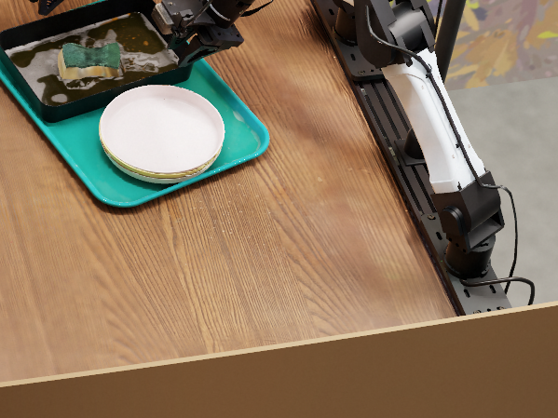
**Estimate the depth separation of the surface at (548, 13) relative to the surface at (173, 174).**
1.27 m

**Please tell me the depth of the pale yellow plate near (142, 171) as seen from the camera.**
2.57 m

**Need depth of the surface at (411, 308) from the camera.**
2.51 m

